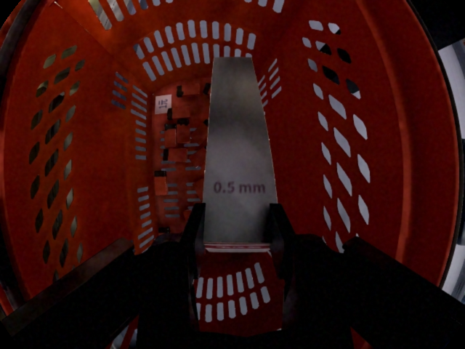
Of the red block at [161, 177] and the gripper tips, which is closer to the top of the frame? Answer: The red block at [161, 177].
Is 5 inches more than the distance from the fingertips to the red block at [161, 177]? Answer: No.
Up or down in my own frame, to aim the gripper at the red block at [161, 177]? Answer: down
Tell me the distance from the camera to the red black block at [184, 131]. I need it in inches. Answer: 12.4
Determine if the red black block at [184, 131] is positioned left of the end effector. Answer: Yes.
